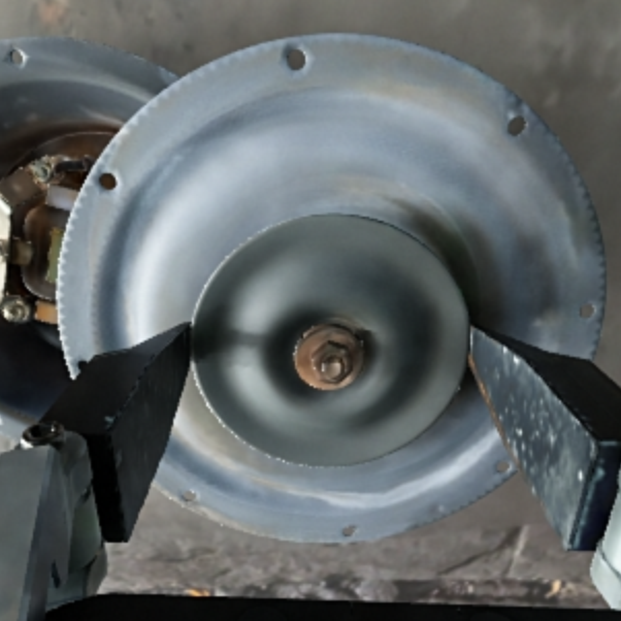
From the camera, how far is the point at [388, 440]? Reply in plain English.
The point at [388, 440] has a depth from the camera of 5.5 in.
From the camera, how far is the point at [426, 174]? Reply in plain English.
The point at [426, 174] has a depth from the camera of 4.8 in.
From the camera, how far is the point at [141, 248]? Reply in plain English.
The point at [141, 248] has a depth from the camera of 5.1 in.
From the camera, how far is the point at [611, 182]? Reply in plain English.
The point at [611, 182] has a depth from the camera of 7.7 in.
